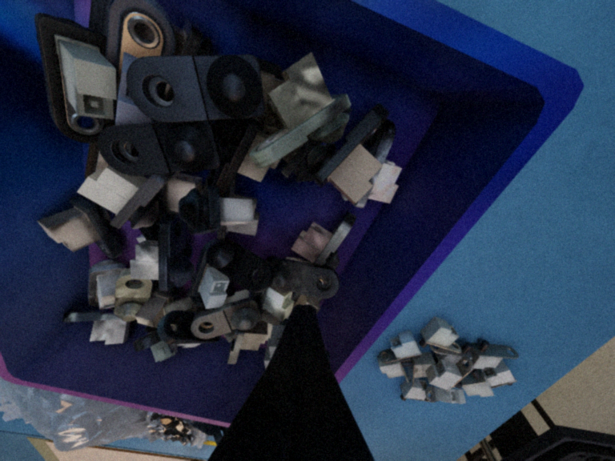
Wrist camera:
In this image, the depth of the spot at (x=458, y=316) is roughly 19.7cm.
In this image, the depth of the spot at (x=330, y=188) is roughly 14.4cm.
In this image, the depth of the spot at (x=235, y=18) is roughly 10.7cm.
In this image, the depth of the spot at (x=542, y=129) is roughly 7.2cm.
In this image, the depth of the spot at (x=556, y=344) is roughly 20.9cm.
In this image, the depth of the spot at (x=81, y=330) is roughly 18.5cm.
